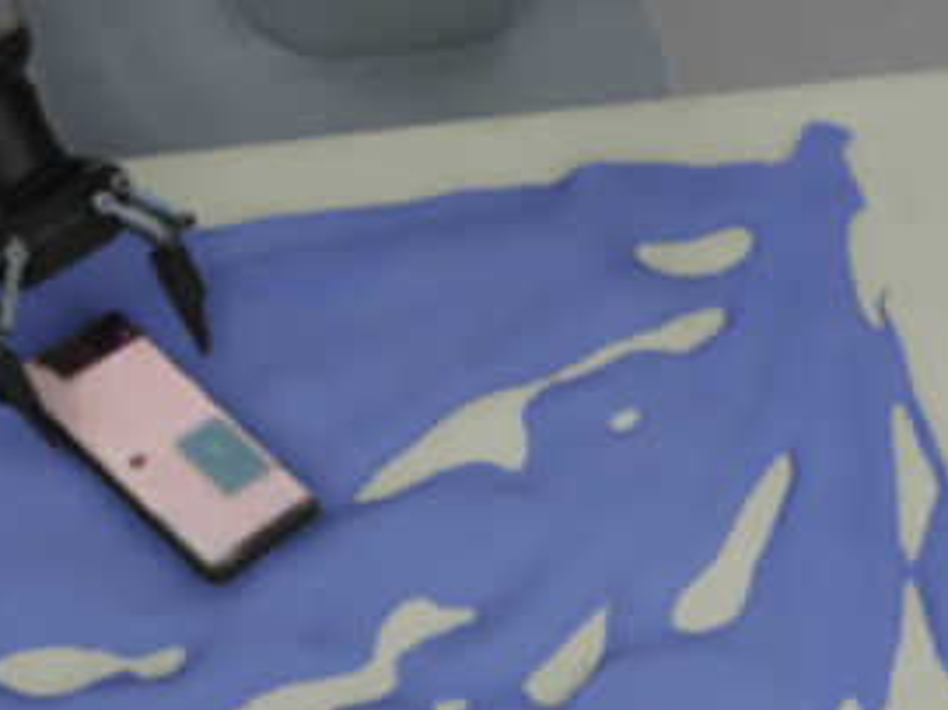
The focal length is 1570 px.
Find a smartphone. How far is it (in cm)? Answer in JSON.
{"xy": [218, 477], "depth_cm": 81.5}
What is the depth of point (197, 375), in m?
0.85
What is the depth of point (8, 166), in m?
0.72
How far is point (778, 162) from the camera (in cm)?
103.9
